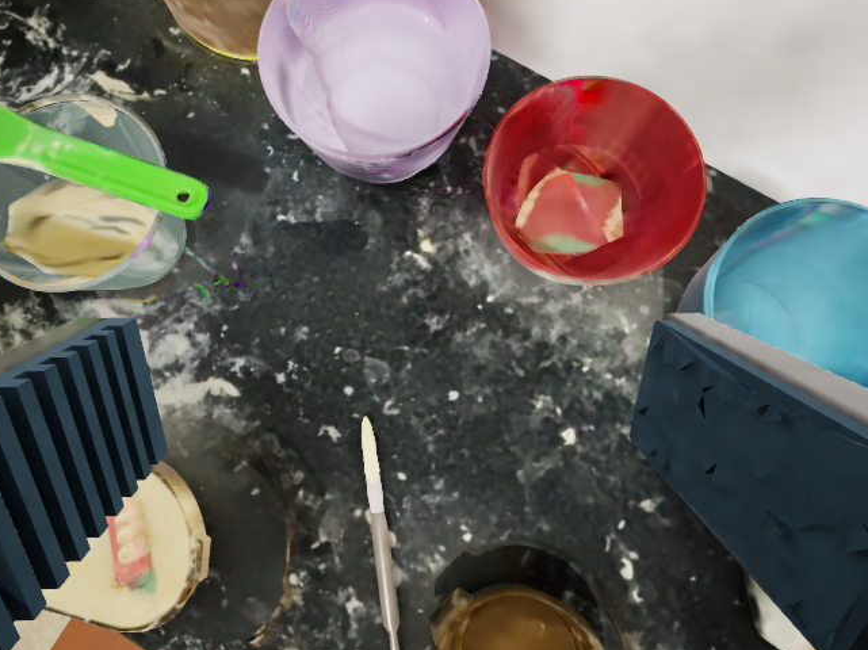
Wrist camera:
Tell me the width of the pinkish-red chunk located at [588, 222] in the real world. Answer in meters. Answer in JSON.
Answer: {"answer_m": 0.054}
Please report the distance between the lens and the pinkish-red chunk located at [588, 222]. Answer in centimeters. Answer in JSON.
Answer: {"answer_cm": 23.8}
